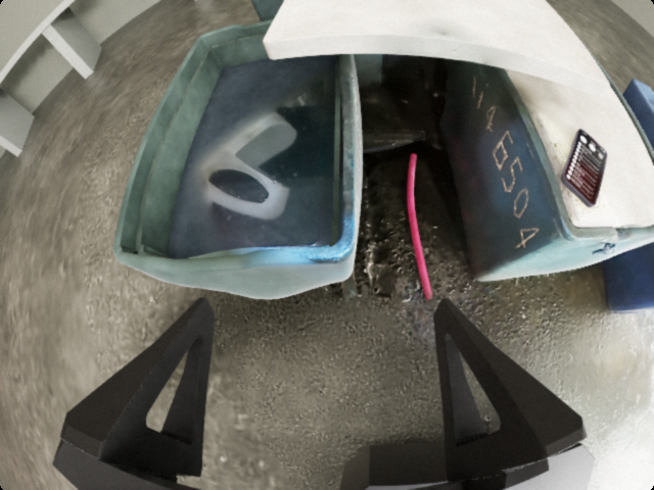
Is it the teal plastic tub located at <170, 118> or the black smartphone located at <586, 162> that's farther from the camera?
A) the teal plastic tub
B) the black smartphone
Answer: A
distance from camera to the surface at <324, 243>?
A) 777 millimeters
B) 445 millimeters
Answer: B
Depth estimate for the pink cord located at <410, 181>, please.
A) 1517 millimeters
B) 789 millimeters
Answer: B
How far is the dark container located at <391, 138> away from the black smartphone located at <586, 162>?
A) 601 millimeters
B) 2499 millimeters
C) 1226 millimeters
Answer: A
